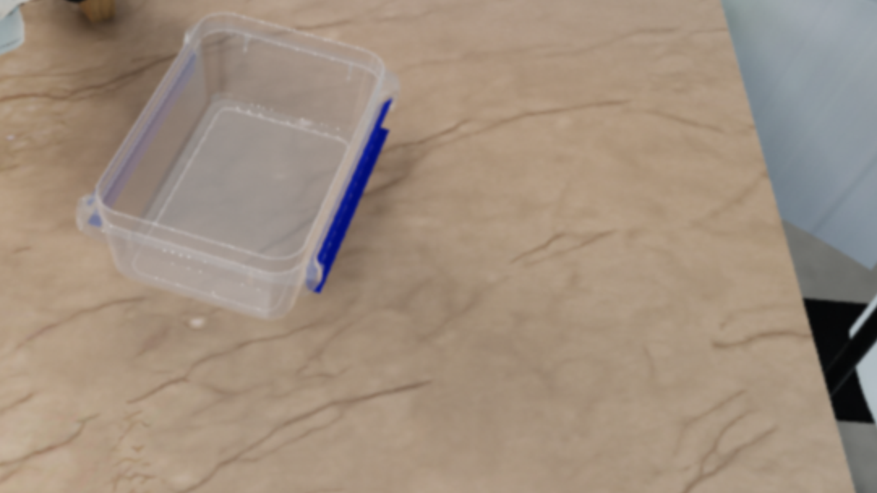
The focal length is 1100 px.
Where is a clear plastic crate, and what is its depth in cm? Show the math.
Location: (187, 182)
Edges: (139, 118), (354, 209)
Span in the image = √((354 - 139)² + (209 - 118)²) = 233 px
Real span ≈ 14.0 cm
Depth = focal length · real span / span in the image = 1100 · 14.0 / 233 = 66.1 cm
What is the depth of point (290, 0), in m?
0.824
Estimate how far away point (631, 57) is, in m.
0.817
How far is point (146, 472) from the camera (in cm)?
58.8
